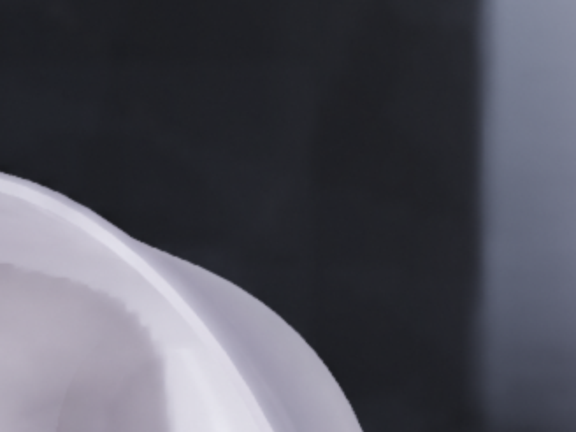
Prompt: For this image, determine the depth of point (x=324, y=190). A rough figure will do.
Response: 0.32 m.

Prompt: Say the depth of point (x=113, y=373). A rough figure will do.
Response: 0.23 m.

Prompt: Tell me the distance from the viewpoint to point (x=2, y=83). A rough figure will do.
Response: 0.38 m.

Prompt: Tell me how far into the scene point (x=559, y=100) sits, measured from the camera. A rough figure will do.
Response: 0.28 m.

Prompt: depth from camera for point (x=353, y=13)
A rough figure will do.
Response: 0.31 m.

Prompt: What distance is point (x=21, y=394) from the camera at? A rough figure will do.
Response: 0.23 m.

